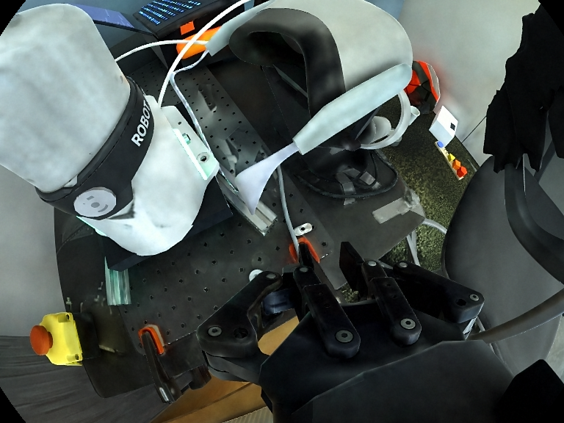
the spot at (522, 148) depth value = 156mm
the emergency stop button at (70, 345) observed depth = 174mm
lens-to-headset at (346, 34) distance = 133mm
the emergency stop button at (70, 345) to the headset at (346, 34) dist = 460mm
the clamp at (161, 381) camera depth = 187mm
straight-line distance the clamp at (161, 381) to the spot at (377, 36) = 394mm
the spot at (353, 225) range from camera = 295mm
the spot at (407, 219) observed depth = 296mm
